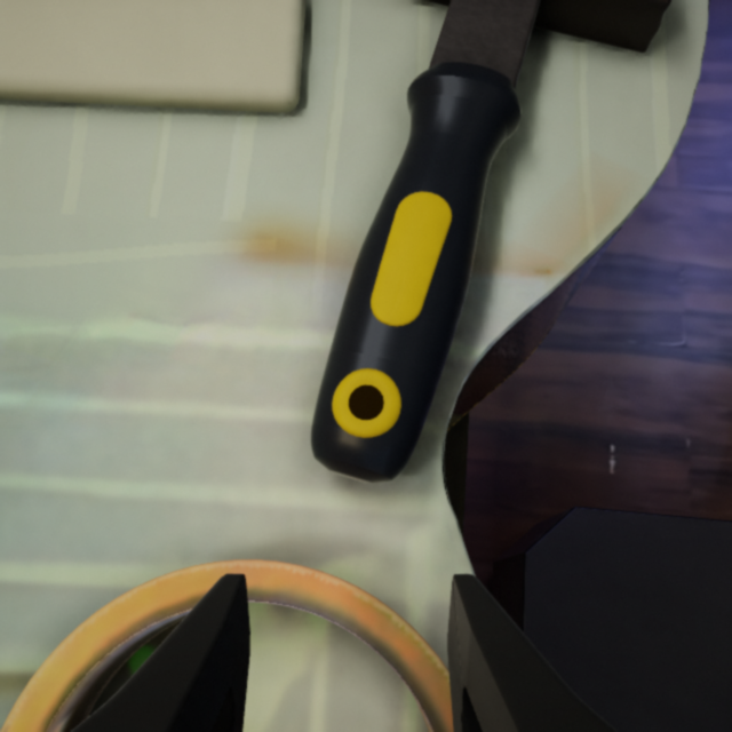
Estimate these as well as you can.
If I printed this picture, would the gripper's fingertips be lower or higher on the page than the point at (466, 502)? In the picture, the gripper's fingertips appear lower than the point at (466, 502).
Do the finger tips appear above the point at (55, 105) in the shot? No.
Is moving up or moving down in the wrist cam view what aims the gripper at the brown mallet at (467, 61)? In the picture, up.
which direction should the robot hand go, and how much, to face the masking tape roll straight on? About 54 mm left and 35 mm down.
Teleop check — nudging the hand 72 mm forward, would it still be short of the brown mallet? Yes.
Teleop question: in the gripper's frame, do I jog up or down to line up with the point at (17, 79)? To aim directly at the point at (17, 79), the end effector must shift, in its own frame, up.
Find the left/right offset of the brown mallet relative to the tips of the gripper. About 29 mm right.
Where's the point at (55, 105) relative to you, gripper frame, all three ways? The point at (55, 105) is 80 mm left, 49 mm up and 134 mm forward.
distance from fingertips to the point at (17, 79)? About 167 mm from the point at (17, 79).
